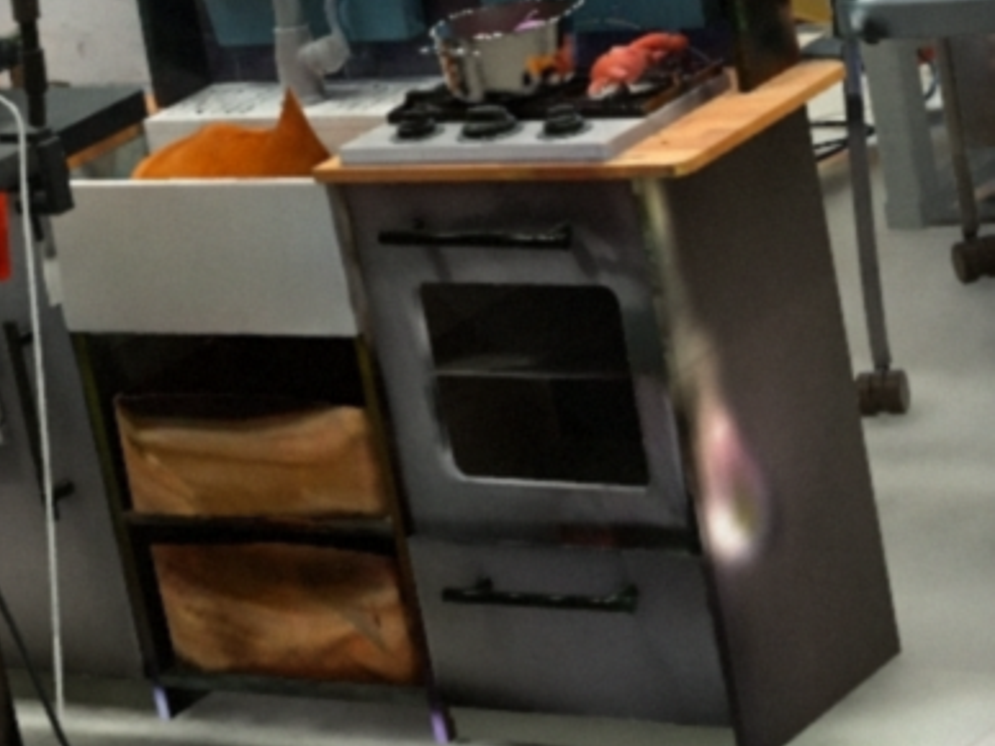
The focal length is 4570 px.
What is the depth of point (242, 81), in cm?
452.5
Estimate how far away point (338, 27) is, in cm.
433.9
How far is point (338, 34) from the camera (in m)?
4.34
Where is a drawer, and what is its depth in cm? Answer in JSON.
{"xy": [543, 626], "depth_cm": 417.4}
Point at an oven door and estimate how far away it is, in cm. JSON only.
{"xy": [608, 487], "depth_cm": 408.3}
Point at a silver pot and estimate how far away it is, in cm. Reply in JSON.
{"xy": [474, 70], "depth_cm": 405.9}
